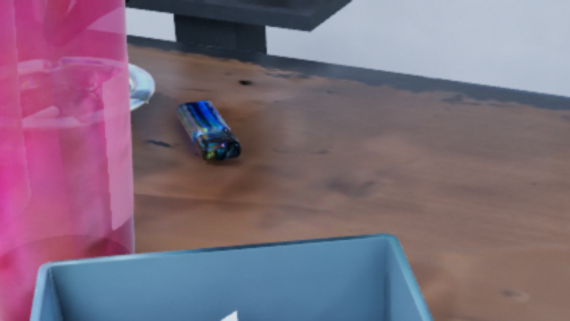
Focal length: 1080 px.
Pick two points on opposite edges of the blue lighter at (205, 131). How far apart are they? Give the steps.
Physical size ~ 2.3 cm
Opposite edges: (192, 140), (224, 121)
Size in the image = sqrt((224 - 192)**2 + (140 - 121)**2) = 37 px
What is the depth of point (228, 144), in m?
0.61
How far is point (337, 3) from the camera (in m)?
0.87
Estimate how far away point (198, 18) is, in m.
0.88
